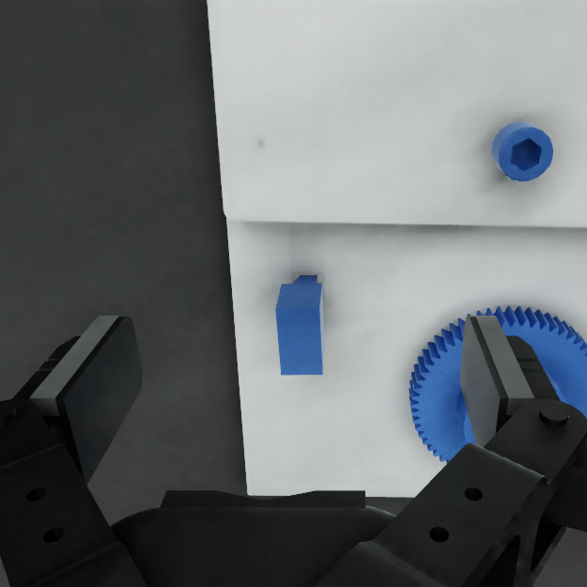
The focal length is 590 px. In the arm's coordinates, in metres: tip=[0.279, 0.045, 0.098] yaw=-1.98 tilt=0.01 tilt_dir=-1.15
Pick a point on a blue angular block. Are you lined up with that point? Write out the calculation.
Blue angular block: pixel (293, 342)
Spot straight below the gripper: (303, 327)
Offset right in the picture ≈ -0.002 m
Offset up in the picture ≈ -0.004 m
Picture right, in the arm's axes = (cos(yaw), sin(yaw)) = (cos(-1.98), sin(-1.98)) = (-0.398, -0.917)
Picture up, in the arm's axes = (-sin(yaw), cos(yaw)) = (0.917, -0.398)
Move = offset right × picture right + offset up × picture up = -0.002 × (-0.398, -0.917) + (-0.004) × (0.917, -0.398) = (-0.003, 0.003) m
Goal = tip + move = (0.279, 0.045) + (-0.003, 0.003) = (0.276, 0.048) m
Distance to move = √((-0.003)² + 0.003²) = 0.004 m
Lined up (within 0.02 m)? 0.004 < 0.02, so yes
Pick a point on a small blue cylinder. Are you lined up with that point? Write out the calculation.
Small blue cylinder: pixel (528, 153)
Spot straight below the gripper: (303, 327)
Offset right in the picture ≈ 0.056 m
Offset up in the picture ≈ 0.046 m
Picture right, in the arm's axes = (cos(yaw), sin(yaw)) = (cos(-1.98), sin(-1.98)) = (-0.398, -0.917)
Picture up, in the arm's axes = (-sin(yaw), cos(yaw)) = (0.917, -0.398)
Move = offset right × picture right + offset up × picture up = 0.056 × (-0.398, -0.917) + 0.046 × (0.917, -0.398) = (0.020, -0.070) m
Goal = tip + move = (0.279, 0.045) + (0.020, -0.070) = (0.299, -0.025) m
Distance to move = √(0.020² + (-0.070)²) = 0.073 m
Lined up (within 0.02 m)? 0.073 ≥ 0.02, so no
